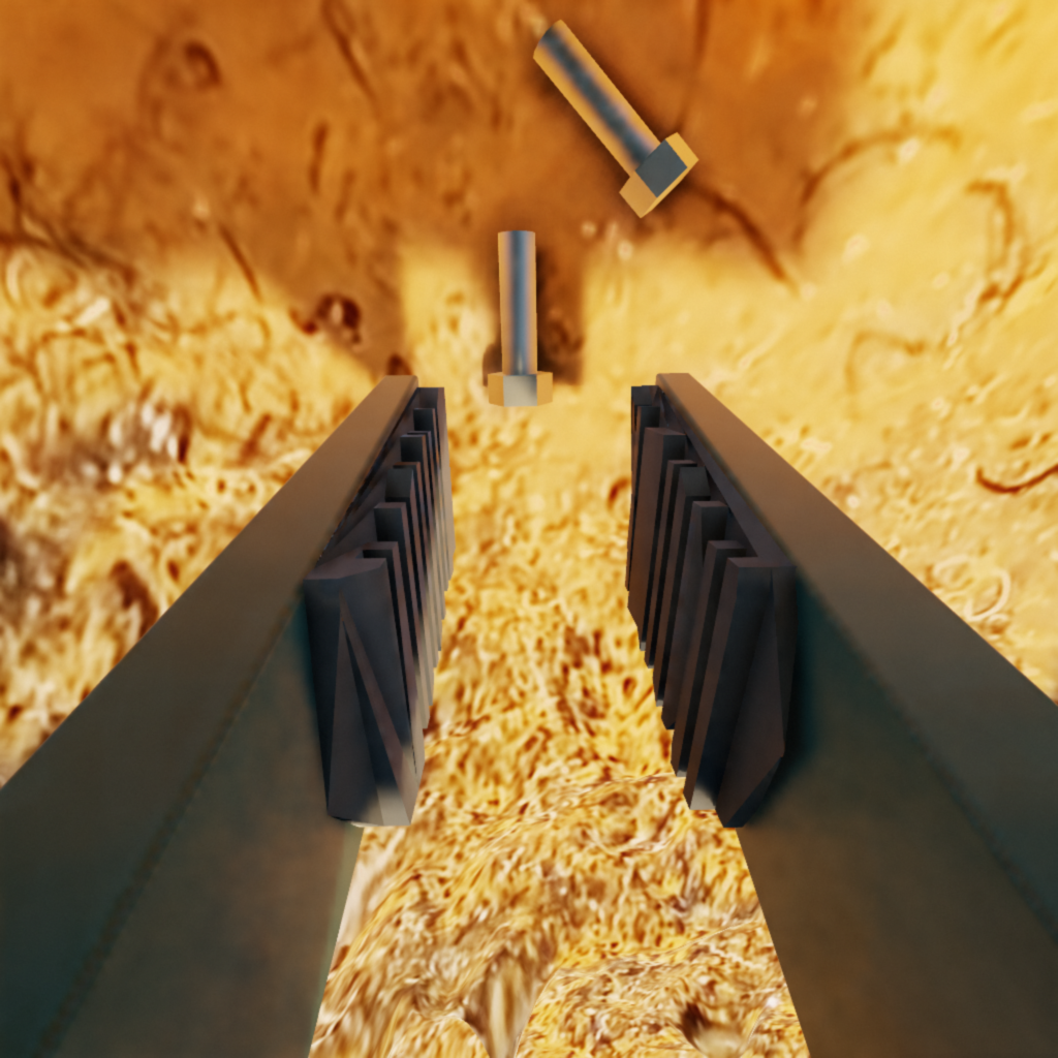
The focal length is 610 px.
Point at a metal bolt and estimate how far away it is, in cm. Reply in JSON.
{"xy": [515, 319], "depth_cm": 10.0}
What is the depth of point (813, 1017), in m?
0.035
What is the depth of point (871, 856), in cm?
2.9
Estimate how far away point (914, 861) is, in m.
0.026
